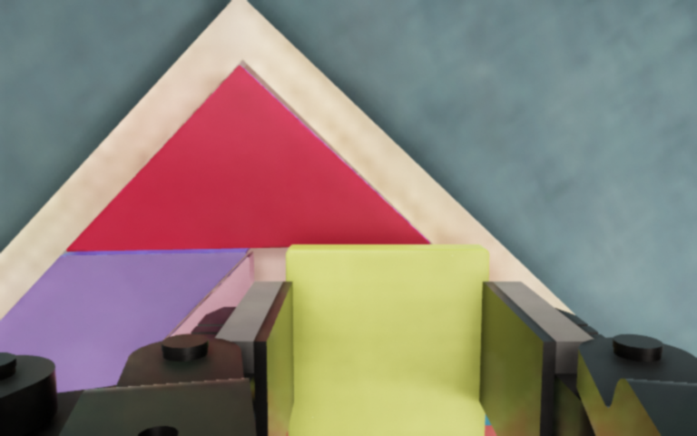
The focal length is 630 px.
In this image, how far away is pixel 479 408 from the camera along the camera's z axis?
0.368 feet

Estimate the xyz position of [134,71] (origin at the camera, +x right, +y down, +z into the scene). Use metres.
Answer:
(-0.042, -0.029, 0.124)

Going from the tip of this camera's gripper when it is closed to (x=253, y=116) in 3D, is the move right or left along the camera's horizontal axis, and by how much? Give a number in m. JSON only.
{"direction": "left", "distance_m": 0.024}

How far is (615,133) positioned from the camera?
12.7 centimetres

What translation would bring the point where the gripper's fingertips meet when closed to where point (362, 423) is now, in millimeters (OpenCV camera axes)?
(-4, 15, 5)

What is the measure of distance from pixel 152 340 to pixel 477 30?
0.088 metres

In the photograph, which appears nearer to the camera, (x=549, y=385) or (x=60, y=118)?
(x=549, y=385)

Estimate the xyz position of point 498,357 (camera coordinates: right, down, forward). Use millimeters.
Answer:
(23, 22, 98)

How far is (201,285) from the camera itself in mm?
120

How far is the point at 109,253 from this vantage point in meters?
0.120

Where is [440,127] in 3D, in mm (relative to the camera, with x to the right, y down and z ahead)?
(19, -18, 126)

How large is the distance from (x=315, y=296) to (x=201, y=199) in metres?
0.029

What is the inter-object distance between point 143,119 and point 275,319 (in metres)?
0.052

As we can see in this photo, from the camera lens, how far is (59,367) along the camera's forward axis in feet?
0.398

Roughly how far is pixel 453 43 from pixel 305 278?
0.055 metres

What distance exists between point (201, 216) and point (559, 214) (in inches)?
2.82

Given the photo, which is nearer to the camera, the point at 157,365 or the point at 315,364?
the point at 157,365

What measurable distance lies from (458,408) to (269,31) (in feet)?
0.250

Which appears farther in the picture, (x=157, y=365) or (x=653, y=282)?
(x=653, y=282)

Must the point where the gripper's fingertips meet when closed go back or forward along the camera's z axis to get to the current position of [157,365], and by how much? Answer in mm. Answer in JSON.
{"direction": "back", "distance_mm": 43}

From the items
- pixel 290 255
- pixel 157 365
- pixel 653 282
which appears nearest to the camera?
pixel 157 365

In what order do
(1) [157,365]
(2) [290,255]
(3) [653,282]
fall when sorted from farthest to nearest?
(3) [653,282] → (2) [290,255] → (1) [157,365]

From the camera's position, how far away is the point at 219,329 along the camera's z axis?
95 mm

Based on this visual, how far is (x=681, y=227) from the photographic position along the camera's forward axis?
13.0 cm

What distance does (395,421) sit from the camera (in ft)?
0.369

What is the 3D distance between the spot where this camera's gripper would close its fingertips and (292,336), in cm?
1.7

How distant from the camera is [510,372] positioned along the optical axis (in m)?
0.091
